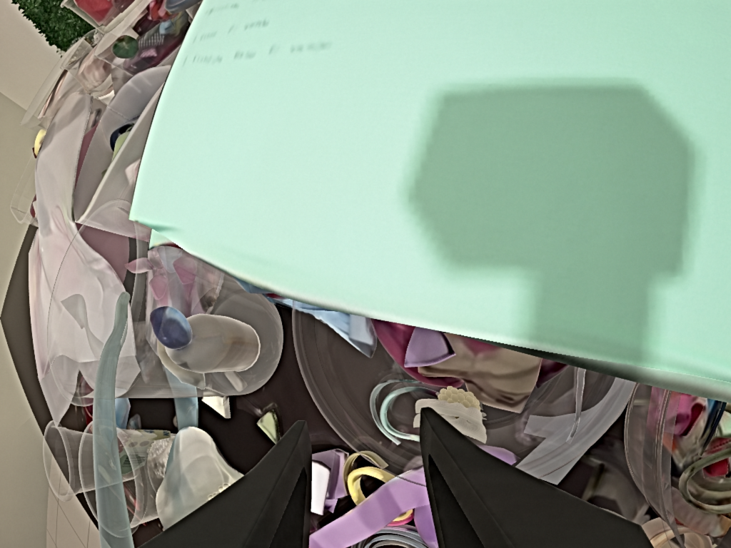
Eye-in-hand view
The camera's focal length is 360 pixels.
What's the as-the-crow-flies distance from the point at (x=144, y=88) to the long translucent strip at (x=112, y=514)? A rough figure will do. I'd say 18 inches.
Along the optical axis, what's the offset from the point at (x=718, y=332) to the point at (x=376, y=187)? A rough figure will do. Close to 1 inch.
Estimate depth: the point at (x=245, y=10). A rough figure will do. Approximately 4 inches.
